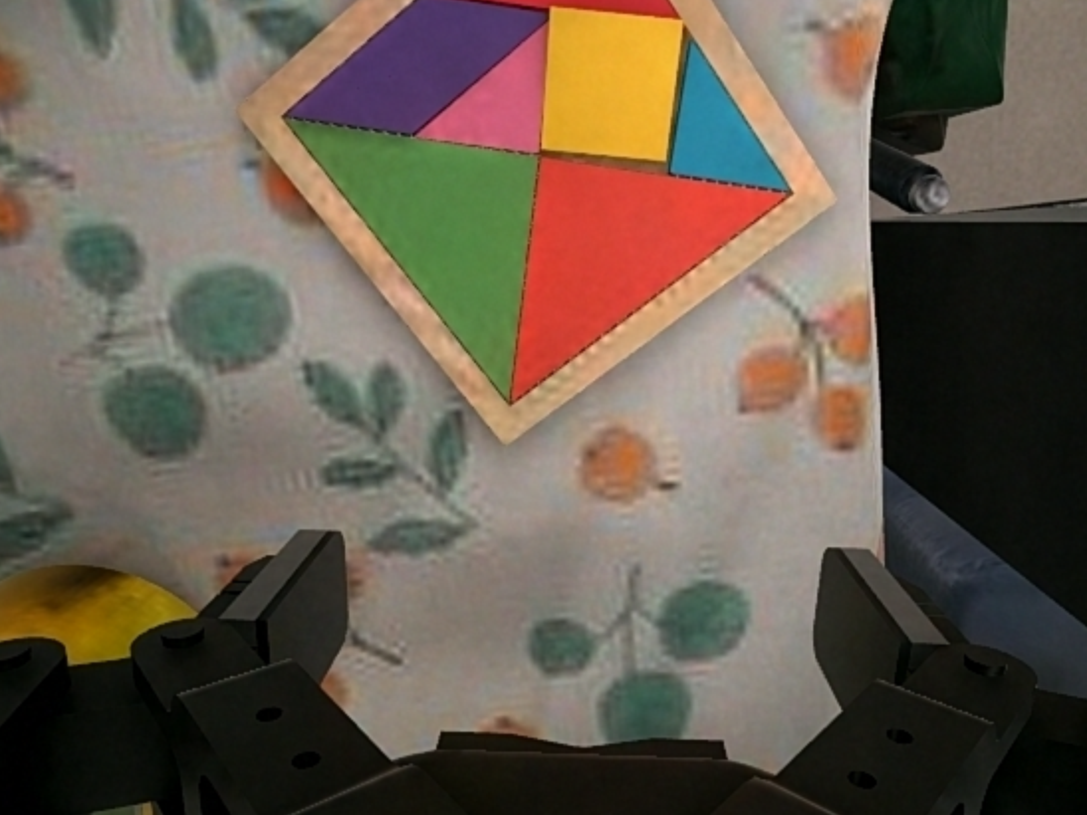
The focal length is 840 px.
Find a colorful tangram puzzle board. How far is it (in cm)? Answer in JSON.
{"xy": [296, 78], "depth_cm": 22.7}
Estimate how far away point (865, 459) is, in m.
0.266
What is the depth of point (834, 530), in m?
0.272
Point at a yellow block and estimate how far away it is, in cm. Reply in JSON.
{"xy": [621, 78], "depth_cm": 22.4}
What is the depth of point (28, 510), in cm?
27.0
